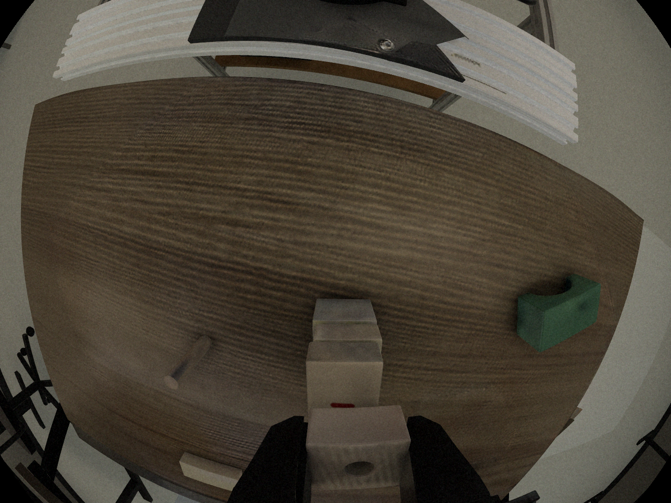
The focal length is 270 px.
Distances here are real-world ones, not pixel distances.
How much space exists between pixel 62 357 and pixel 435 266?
373mm

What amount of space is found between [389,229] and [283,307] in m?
0.075

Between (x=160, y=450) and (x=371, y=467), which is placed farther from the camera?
(x=160, y=450)

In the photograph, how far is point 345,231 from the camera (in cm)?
14.4

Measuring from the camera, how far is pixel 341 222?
0.470 ft

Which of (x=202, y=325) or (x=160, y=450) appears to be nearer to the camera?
(x=202, y=325)

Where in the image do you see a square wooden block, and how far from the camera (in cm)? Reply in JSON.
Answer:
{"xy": [351, 432], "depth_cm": 6.7}

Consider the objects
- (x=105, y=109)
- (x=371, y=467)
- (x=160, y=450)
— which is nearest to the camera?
(x=371, y=467)

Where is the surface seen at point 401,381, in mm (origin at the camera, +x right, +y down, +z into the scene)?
(44, 87, 163)

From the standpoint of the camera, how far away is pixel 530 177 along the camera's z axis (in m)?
0.137

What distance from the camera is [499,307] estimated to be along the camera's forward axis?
153mm

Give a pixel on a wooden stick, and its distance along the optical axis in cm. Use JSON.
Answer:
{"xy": [194, 352], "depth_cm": 13.6}

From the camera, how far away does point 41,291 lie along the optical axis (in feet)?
0.509

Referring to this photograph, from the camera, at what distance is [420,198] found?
5.53 inches

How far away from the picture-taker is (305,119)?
5.22 inches

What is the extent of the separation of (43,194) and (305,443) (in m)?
0.287

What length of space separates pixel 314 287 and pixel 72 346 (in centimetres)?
26.2

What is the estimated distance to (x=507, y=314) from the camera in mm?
154

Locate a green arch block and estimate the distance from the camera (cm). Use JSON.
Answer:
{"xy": [549, 315], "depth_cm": 12.2}

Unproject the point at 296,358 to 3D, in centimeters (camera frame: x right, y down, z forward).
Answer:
(-2.4, 6.7, 15.9)
